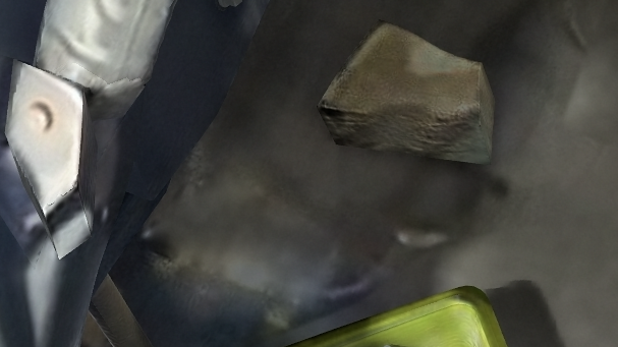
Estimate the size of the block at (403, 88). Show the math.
True span ≈ 13.7 cm
Endpoints: (334, 78), (494, 101)
Span in pixels = sqrt((494 - 334)^2 + (101 - 78)^2) = 162 px
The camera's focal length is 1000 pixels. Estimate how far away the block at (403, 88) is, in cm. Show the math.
Distance = focal length * true span / span in pixels = 1000 * 13.7 / 162 = 84.6 cm
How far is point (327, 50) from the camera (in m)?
0.934
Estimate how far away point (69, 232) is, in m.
0.325
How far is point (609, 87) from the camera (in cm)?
84.0
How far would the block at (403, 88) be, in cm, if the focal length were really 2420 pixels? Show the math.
Distance = focal length * true span / span in pixels = 2420 * 13.7 / 162 = 204.7 cm
